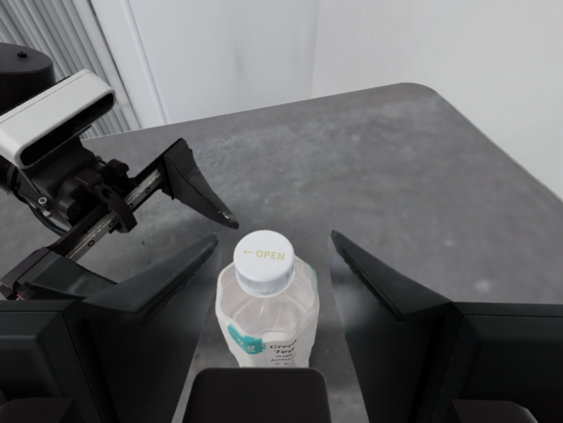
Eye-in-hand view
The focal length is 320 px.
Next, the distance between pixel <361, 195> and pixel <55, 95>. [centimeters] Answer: About 36.7 centimetres.
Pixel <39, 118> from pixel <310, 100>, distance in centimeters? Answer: 49.3 centimetres or so.
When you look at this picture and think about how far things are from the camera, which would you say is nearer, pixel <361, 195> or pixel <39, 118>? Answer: pixel <39, 118>
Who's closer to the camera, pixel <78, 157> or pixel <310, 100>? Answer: The nearer one is pixel <78, 157>.
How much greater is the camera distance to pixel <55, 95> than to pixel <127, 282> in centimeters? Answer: Pixel <55, 95> is 12.1 centimetres farther back.
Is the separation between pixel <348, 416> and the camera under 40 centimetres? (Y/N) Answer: Y.
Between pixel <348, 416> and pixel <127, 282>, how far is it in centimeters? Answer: approx 28.8 centimetres
